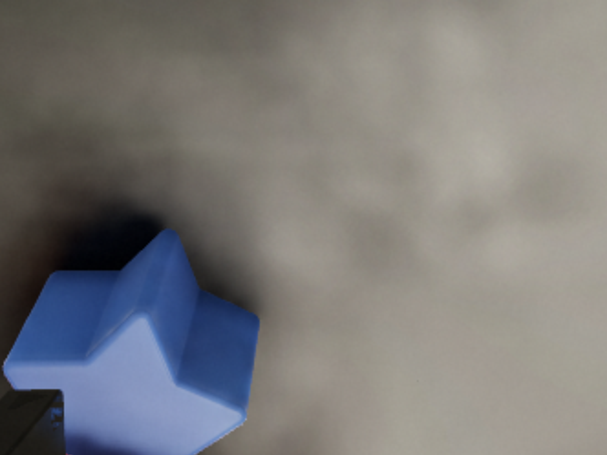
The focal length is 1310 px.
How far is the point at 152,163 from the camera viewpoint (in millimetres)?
260

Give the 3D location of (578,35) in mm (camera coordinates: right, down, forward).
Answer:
(53, -37, 248)

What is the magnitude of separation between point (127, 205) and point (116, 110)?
20 millimetres

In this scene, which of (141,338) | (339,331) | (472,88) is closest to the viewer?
(141,338)

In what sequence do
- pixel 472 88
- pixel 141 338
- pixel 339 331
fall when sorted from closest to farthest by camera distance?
pixel 141 338 → pixel 472 88 → pixel 339 331

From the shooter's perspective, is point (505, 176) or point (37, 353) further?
point (505, 176)

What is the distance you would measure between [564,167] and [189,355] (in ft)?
0.269

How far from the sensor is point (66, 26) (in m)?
0.250

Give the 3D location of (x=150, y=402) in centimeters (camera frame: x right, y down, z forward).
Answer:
(-2.7, 3.1, 23.5)

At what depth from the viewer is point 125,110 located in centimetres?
25.6

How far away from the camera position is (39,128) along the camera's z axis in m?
0.258

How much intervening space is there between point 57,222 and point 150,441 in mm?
53

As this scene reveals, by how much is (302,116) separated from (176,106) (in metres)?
0.025

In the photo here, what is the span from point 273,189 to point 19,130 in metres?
0.051

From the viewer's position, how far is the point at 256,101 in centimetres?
25.5

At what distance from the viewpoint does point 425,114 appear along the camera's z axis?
25.5 centimetres

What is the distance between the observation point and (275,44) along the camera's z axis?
0.250m

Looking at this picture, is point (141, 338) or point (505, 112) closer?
point (141, 338)

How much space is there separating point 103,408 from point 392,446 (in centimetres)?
7.4

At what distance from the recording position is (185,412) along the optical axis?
235 millimetres

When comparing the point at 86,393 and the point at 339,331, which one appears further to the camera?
the point at 339,331

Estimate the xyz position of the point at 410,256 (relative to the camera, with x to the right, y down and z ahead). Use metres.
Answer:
(0.022, 0.006, 0.266)

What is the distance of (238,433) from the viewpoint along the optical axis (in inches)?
11.12
